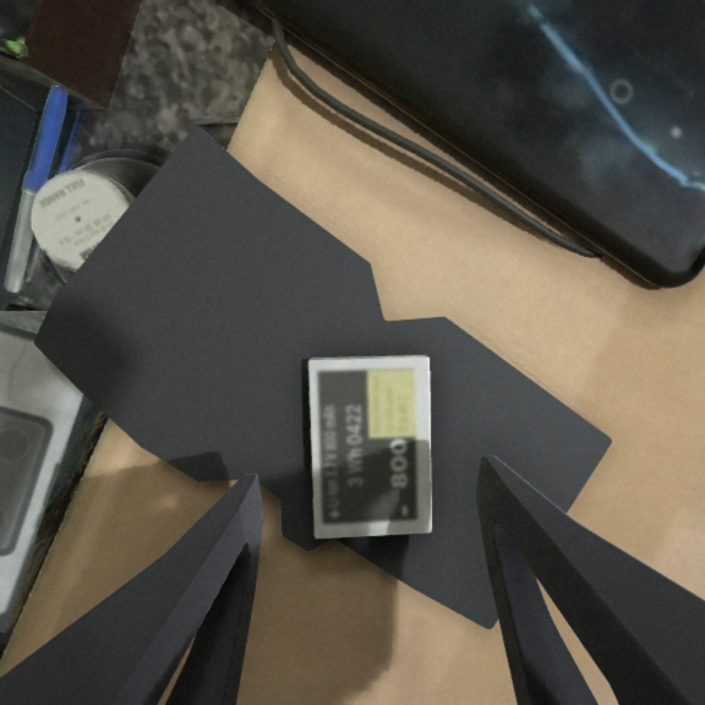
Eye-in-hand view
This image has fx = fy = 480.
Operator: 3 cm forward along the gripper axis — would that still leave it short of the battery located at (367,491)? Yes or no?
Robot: no
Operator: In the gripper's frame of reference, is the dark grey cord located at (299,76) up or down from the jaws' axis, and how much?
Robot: 8.5 cm up
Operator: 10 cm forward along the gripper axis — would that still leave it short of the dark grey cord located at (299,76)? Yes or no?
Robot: no
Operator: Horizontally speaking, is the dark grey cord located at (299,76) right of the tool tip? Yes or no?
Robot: no
